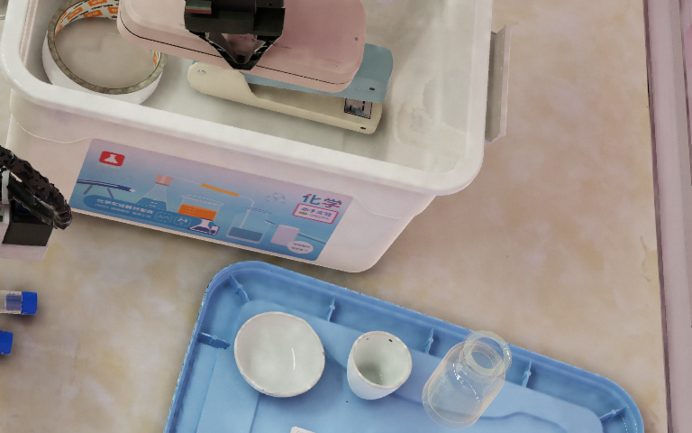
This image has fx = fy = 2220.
| camera depth of the white porcelain dish seen at x=280, y=370 (feet) | 5.1 |
| depth reading for point x=396, y=405 (feet) | 5.1 |
| distance camera to the clear jar seen at x=478, y=374 (feet) | 4.9 |
| distance between the white crucible seen at x=387, y=358 and the clear jar seen at x=478, y=374 (feet) | 0.3 |
| sensor-to-white crucible seen at x=387, y=358 distance (feet) | 5.1 |
| point x=252, y=262 depth (feet) | 5.2 |
